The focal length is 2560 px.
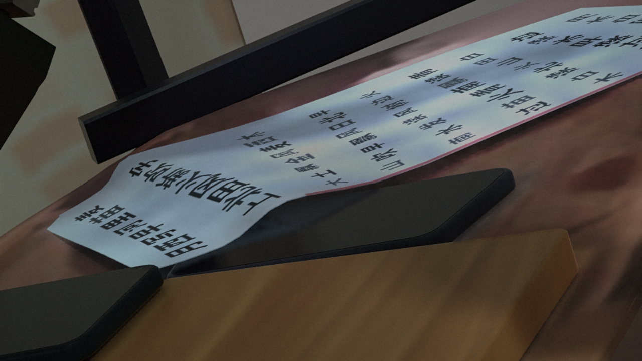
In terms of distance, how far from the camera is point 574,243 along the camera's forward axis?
37.60 inches

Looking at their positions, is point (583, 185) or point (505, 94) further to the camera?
point (505, 94)

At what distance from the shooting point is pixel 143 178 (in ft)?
3.910

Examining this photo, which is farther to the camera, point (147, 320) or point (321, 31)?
point (321, 31)

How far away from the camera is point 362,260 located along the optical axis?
0.956 metres

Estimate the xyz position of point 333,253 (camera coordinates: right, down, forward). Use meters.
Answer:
(0.005, 0.029, 1.008)

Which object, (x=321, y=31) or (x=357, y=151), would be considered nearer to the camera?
(x=357, y=151)

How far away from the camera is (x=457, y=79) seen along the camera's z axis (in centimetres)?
122.7

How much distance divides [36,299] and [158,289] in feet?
0.163

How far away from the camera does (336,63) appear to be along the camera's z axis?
235.0cm

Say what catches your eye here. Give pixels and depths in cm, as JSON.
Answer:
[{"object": "printed paper sheet", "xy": [214, 180], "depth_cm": 113.8}]

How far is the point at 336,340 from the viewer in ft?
2.889

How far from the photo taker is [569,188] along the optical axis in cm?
101.9

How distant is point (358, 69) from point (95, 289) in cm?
36.1

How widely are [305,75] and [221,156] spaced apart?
1154 millimetres

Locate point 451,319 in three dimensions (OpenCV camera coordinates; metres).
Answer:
(0.044, 0.047, 0.866)

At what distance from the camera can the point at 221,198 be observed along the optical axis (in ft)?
3.645

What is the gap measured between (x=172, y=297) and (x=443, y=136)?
0.191 metres
